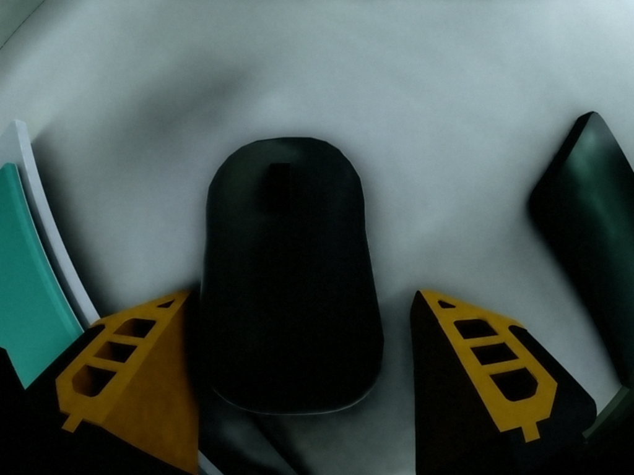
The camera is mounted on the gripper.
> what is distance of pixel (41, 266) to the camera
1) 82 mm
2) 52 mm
1
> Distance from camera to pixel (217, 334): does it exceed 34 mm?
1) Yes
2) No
1
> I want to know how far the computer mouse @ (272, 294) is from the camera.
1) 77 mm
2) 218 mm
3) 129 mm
1
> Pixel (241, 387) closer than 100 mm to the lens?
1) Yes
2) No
1
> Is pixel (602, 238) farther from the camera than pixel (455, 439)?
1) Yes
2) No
1
